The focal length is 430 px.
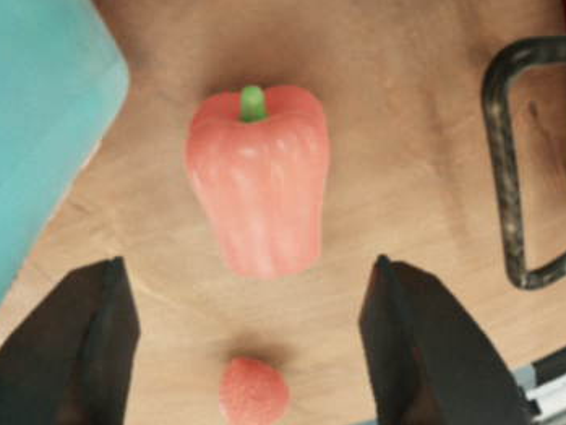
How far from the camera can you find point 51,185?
0.194ft

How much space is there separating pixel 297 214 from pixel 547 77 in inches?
4.58

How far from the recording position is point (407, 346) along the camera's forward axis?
6.6 centimetres

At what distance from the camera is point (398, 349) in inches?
2.76

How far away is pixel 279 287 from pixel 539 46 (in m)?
0.148

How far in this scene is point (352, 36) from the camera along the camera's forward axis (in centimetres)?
13.2

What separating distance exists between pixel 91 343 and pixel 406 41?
0.424 ft

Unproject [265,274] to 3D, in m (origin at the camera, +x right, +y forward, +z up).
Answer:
(-0.006, 0.140, -0.021)

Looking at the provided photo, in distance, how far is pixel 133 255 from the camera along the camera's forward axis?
0.182 m

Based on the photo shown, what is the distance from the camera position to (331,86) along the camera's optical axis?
142 millimetres

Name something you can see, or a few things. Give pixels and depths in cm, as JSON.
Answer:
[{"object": "red strawberry toy", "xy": [253, 385], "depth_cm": 20.5}]

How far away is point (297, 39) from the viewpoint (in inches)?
5.17

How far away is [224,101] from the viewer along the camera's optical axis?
0.128 metres

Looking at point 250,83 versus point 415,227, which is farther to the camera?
point 415,227

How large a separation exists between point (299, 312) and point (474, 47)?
0.144 m

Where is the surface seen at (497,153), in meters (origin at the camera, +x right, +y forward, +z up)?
(0.062, 0.111, 0.016)

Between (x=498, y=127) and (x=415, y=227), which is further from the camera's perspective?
(x=415, y=227)

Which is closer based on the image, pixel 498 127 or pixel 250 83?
pixel 498 127
